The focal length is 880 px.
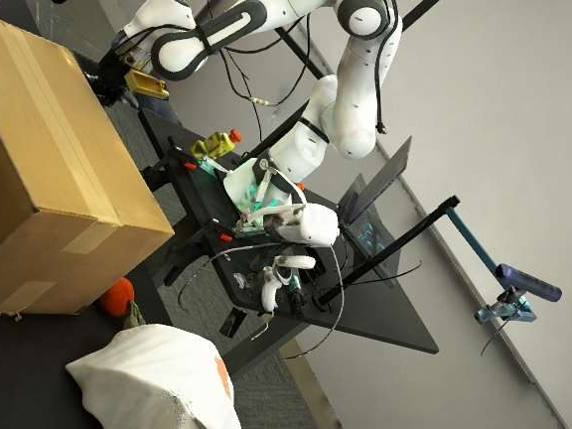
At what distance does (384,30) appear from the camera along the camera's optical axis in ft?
6.201

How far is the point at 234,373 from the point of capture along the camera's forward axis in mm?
2963

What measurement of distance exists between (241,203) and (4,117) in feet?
2.773

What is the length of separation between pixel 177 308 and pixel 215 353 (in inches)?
79.00

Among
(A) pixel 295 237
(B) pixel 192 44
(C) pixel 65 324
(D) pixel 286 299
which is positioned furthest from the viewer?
(D) pixel 286 299

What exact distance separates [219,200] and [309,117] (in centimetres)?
30.3

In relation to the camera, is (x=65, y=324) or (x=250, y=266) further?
(x=250, y=266)

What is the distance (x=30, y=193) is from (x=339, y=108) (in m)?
0.903

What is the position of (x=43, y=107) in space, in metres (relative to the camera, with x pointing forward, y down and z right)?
(1.526, -0.184, -0.418)

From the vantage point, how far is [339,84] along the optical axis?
2.030 m

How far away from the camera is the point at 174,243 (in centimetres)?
201.2

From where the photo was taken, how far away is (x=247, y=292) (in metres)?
1.988

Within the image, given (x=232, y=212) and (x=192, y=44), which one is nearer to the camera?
(x=192, y=44)

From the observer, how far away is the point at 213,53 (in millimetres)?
1821

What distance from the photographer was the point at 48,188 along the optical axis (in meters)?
1.367

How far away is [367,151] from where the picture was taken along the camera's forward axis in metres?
2.059

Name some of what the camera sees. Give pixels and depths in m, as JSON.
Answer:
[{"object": "white vr headset", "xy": [301, 230], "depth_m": 1.957}, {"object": "laptop", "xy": [367, 234], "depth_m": 2.377}, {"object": "white vr controller", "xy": [279, 274], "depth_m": 1.976}]

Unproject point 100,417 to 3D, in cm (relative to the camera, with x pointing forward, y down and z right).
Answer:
(150.2, 34.5, -31.5)
